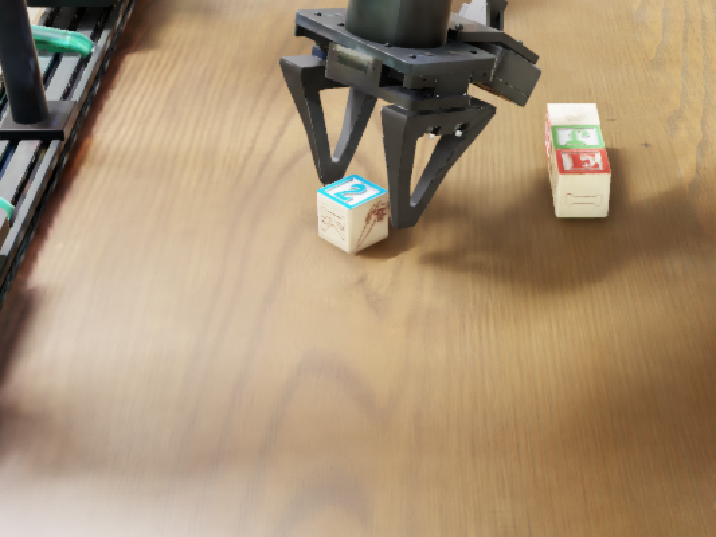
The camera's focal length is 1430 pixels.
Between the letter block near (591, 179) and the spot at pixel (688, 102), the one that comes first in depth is the letter block near (591, 179).
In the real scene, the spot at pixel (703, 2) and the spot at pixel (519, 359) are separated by 0.486 m, point to point.
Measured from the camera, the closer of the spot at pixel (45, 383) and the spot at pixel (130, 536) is the spot at pixel (130, 536).
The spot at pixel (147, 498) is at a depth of 0.647 m.
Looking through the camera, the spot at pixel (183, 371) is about 0.726 m away.
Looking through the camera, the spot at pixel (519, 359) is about 0.726 m away.
